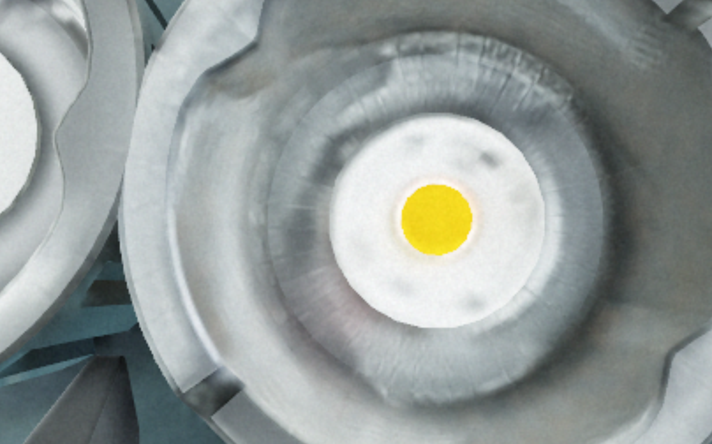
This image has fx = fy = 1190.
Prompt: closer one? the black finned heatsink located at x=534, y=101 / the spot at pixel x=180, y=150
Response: spot at pixel x=180, y=150

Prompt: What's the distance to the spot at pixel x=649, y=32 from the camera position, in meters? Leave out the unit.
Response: 0.114

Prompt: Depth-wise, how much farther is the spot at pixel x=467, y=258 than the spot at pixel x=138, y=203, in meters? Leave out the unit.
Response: 0.031

